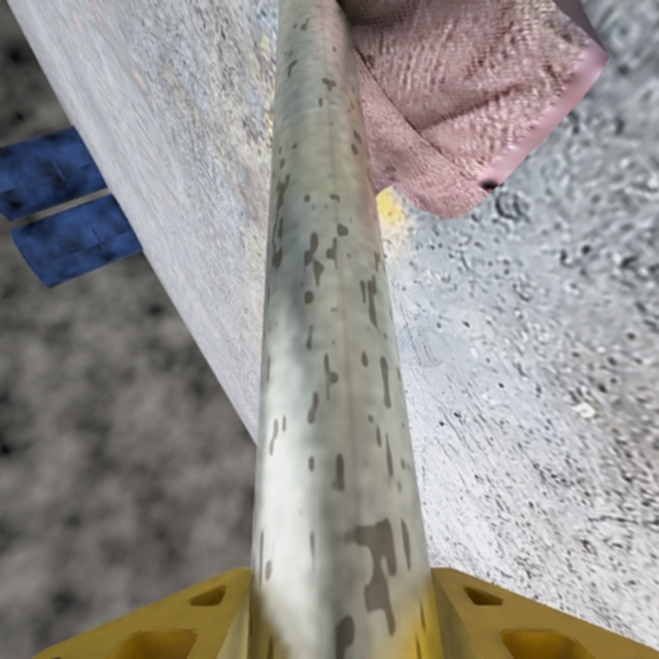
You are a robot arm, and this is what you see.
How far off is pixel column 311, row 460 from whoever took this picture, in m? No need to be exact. 0.07 m.
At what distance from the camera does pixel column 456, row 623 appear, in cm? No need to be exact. 6 cm.
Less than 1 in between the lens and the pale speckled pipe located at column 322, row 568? No.
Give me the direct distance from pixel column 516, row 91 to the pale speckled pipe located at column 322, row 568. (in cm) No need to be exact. 18 cm.
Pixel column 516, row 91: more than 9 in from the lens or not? No.
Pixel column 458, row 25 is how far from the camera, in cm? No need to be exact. 15 cm.
